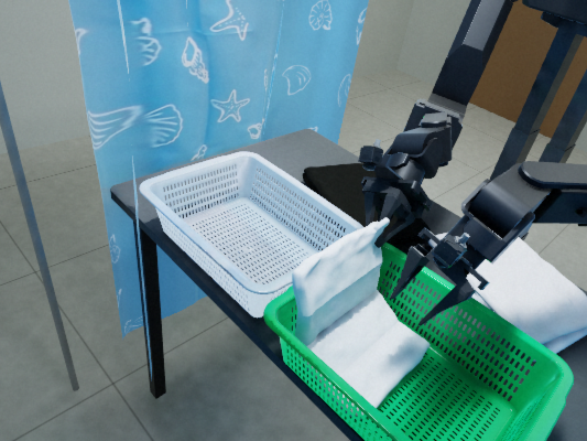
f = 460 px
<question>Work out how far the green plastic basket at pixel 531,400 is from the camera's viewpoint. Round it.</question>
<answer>I'd estimate 62 centimeters.</answer>
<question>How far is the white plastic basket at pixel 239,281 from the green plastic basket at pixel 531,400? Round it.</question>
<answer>It's about 44 centimeters.</answer>
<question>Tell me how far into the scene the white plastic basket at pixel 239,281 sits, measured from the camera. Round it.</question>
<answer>65 centimeters from the camera.</answer>
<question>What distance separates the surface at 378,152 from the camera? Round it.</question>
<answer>Depth: 66 centimeters.</answer>
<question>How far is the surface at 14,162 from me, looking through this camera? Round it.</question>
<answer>The surface at 14,162 sits about 93 centimeters away.</answer>
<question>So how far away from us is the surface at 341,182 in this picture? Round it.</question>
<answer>About 102 centimeters.</answer>
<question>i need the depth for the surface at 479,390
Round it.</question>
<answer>Approximately 67 centimeters.</answer>
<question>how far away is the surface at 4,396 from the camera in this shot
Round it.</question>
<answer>Estimated at 136 centimeters.</answer>
